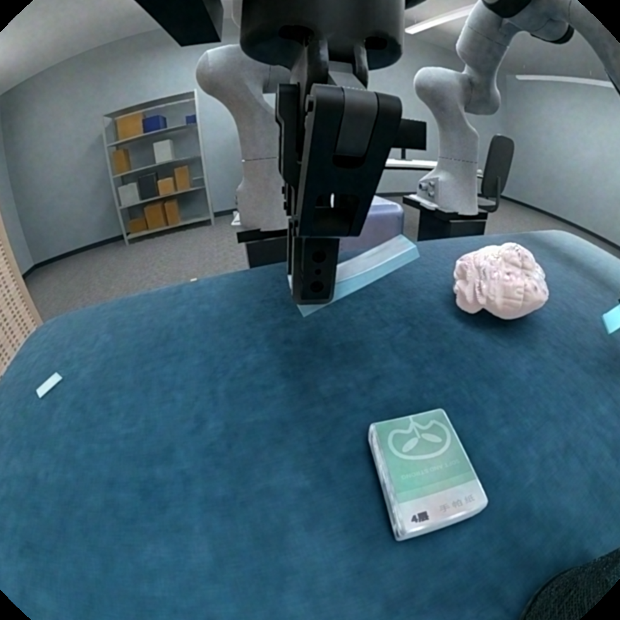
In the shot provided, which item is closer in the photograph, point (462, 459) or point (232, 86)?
point (462, 459)

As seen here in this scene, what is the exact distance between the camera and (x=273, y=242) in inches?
21.44

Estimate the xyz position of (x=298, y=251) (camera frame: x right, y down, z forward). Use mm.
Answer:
(-5, -28, 133)

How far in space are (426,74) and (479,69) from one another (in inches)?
5.13

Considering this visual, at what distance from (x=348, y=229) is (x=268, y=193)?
0.45 metres

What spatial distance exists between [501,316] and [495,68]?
0.61 m

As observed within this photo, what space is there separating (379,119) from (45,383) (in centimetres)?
37.6

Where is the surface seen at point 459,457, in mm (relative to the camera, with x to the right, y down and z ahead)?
(88, 86, 136)

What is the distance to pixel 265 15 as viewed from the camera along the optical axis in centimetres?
6.4

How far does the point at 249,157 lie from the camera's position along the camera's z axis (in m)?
0.47

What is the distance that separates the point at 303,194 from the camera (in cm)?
8.8

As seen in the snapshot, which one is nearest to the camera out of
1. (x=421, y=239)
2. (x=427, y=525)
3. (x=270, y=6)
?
(x=270, y=6)

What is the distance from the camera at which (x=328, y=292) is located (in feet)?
0.46

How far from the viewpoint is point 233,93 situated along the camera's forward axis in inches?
15.33

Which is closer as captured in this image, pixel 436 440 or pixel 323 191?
pixel 323 191

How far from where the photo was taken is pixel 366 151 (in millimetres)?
74

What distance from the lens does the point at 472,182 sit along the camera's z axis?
60.1cm
